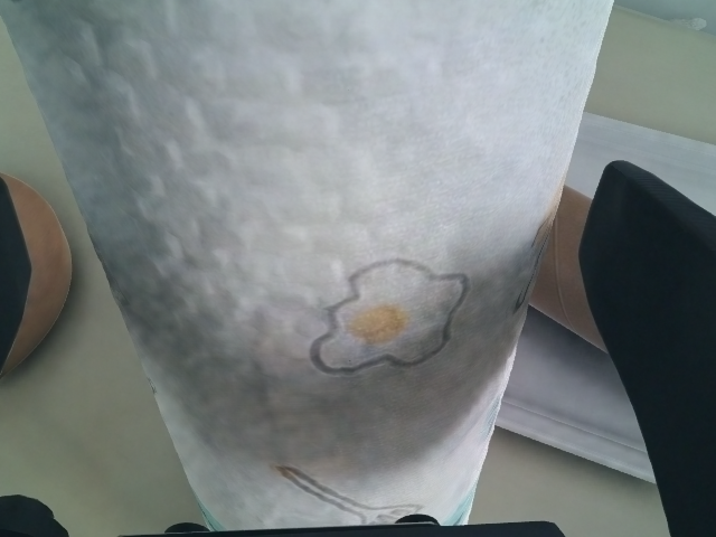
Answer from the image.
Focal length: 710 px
The depth of the point at (496, 326) is 113 mm.
The distance from the point at (18, 354) to the point at (289, 25) is 264 mm.
From the lens, the point at (178, 352) is about 110 mm away.
Of the point at (18, 354) and the point at (242, 342), the one in front from the camera's view is the point at (242, 342).
The 3D distance between the point at (514, 370) and the point at (178, 352) comes to 204 mm.
The camera depth at the point at (289, 25) is 62 mm.
The point at (327, 24) and the point at (496, 326) sit about 64 mm from each other.
